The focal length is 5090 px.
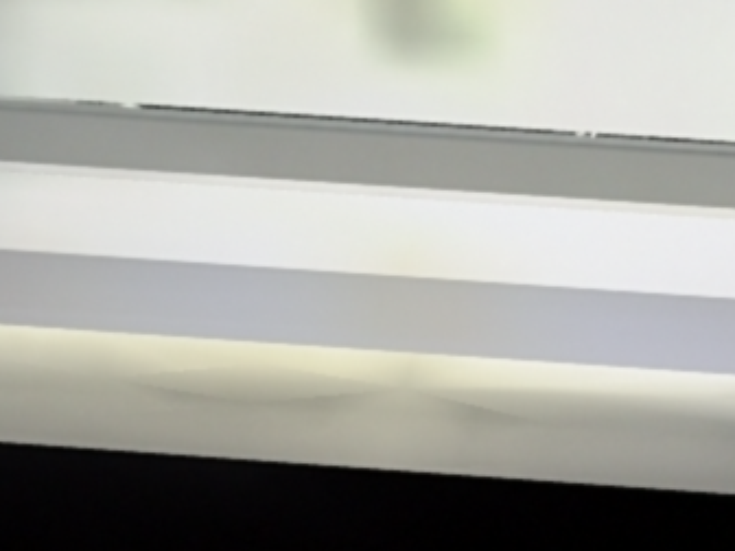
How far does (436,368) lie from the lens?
2.42 metres

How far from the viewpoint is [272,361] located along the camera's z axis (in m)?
2.42

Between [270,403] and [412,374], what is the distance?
7.0 centimetres

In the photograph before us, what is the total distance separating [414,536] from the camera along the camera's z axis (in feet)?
7.79

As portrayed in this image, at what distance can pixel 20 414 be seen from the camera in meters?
2.40

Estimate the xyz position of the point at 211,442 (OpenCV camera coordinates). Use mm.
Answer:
(-73, 78, 2373)

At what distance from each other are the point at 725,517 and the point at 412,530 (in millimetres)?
148

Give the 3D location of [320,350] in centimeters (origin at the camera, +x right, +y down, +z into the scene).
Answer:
(-2.2, 3.6, 242.9)

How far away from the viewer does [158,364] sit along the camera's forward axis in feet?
7.96

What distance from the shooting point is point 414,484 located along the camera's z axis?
2.36 m

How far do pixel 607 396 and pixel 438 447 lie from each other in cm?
8.7

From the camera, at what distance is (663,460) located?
2.35 metres

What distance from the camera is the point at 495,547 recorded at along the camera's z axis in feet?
7.78

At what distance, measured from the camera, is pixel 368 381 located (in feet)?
7.90

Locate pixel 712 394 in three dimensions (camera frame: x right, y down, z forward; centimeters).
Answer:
(16.2, 5.6, 239.2)
